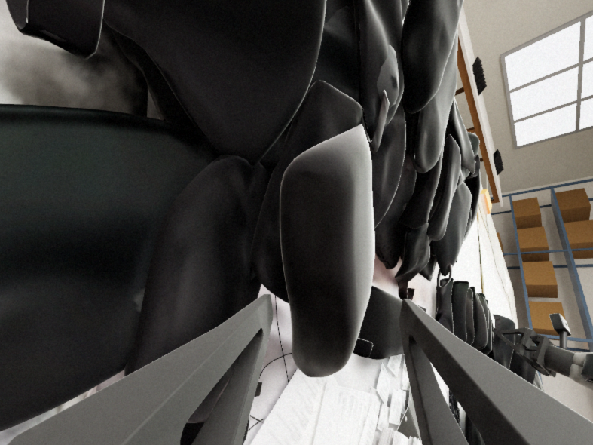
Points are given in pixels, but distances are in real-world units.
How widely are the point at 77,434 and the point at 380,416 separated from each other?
1.252 feet

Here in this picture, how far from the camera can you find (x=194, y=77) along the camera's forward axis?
12.3 centimetres

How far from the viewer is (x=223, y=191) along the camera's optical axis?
12.9 cm

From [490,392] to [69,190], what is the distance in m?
0.141

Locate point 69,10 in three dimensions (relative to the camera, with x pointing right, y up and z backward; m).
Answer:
(-0.072, 0.069, -0.093)

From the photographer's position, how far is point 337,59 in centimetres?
18.1

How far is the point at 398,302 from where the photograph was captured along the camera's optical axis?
329 mm

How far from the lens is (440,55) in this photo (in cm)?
23.1

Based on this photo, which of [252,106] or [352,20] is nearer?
[252,106]

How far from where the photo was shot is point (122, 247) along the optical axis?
10.9 centimetres

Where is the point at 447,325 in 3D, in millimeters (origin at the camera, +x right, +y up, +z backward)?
(329, -221, -464)

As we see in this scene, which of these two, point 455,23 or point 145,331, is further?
point 455,23

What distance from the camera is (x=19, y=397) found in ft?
0.274

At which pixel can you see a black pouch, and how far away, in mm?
(327,340), 123 mm

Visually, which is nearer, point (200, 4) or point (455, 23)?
point (200, 4)

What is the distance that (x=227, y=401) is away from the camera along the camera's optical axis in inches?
3.42

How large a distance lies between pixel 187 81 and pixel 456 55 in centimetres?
37.3
